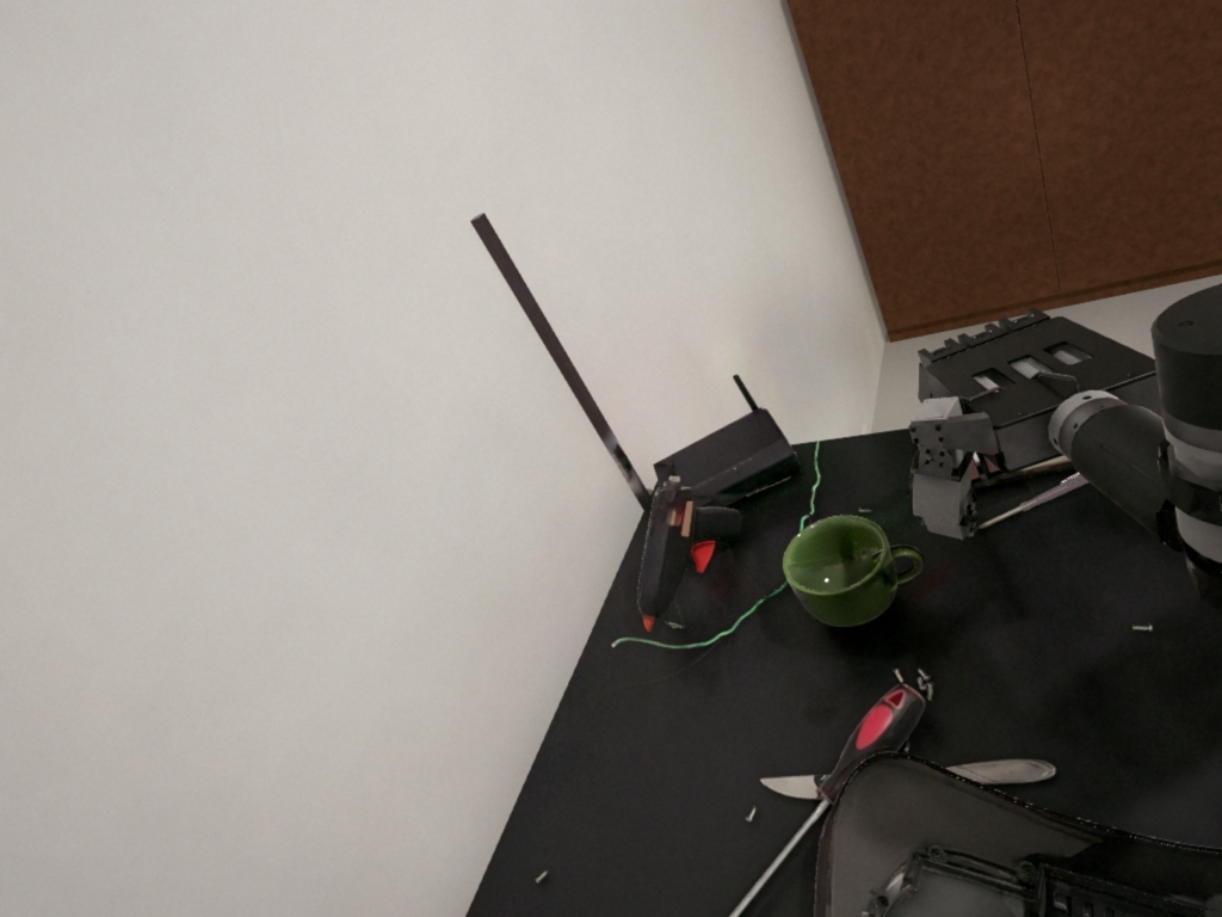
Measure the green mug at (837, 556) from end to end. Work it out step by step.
True size ≈ 10.3 cm
Edge pixels: (805, 527), (890, 605)
Apparent size = √((890 − 805)² + (605 − 527)²) = 115 px
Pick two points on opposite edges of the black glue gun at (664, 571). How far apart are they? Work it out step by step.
True size ≈ 13.1 cm
Edge pixels: (640, 613), (701, 507)
Apparent size = √((701 − 640)² + (613 − 507)²) = 122 px
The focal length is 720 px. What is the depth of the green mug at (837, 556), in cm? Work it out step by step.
Depth = focal length × true size ÷ apparent size = 720 × 10.3 ÷ 115 = 64.5 cm
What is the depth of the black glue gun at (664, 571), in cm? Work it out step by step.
Depth = focal length × true size ÷ apparent size = 720 × 13.1 ÷ 122 = 77.3 cm
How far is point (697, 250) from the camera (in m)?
1.261
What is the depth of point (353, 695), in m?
0.582
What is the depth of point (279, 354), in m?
0.566
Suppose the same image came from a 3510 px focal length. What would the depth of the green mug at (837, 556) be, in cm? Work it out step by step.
Depth = focal length × true size ÷ apparent size = 3510 × 10.3 ÷ 115 = 314.4 cm
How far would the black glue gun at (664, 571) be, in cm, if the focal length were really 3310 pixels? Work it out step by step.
Depth = focal length × true size ÷ apparent size = 3310 × 13.1 ÷ 122 = 355.4 cm
